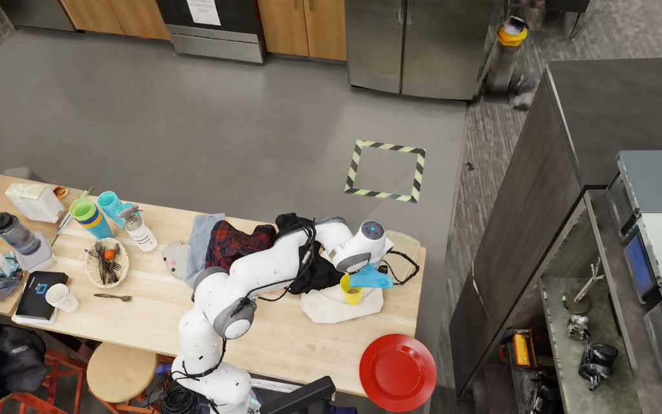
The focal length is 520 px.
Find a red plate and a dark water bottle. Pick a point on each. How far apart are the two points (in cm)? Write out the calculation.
Red plate: at (386, 363), depth ≈ 179.0 cm
Dark water bottle: at (19, 242), depth ≈ 198.5 cm
Difference in the image plane ≈ 144.4 cm
Depth difference = 198.5 - 179.0 = 19.5 cm
Straight-line distance = sqrt(difference in the image plane^2 + depth difference^2) = sqrt(144.4^2 + 19.5^2) = 145.7 cm
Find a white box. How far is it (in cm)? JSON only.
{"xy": [50, 211], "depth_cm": 212.7}
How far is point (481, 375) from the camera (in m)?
2.166
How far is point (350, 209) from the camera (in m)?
3.325
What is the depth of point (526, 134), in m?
1.476
